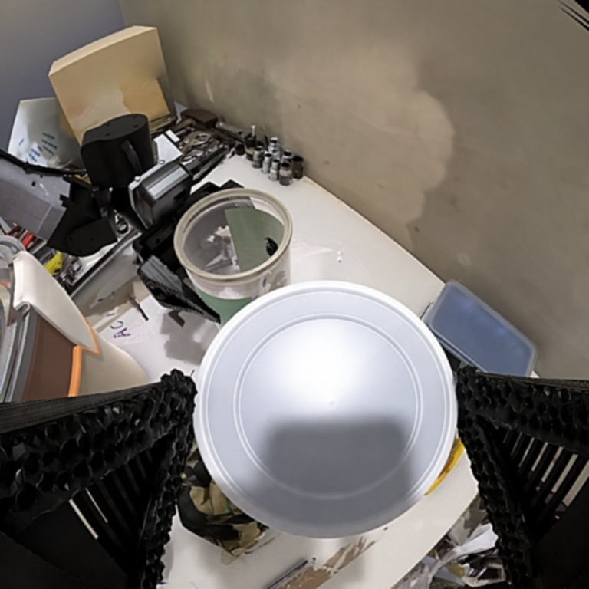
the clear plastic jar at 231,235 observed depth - 26.8 cm
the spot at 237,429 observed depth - 8.4 cm
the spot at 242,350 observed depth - 9.7 cm
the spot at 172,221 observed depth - 25.3 cm
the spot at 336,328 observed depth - 10.1 cm
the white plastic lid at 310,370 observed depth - 9.3 cm
